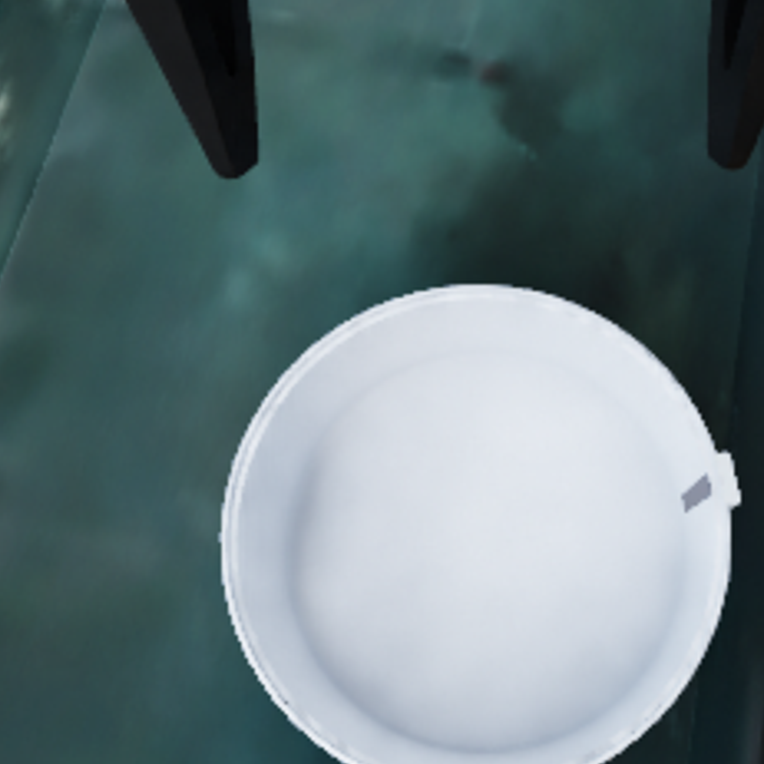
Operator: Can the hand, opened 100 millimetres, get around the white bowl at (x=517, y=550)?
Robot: No
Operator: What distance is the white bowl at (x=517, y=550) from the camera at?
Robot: Around 34.2 centimetres.
